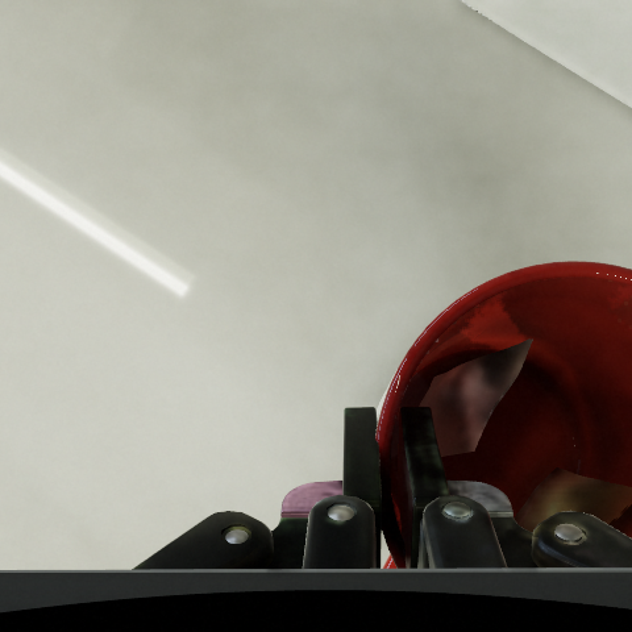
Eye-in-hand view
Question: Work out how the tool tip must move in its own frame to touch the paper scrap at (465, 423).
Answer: Right by 2.4 cm; down by 1.5 cm; forward by 3.5 cm

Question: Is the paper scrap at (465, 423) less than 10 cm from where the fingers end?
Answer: Yes

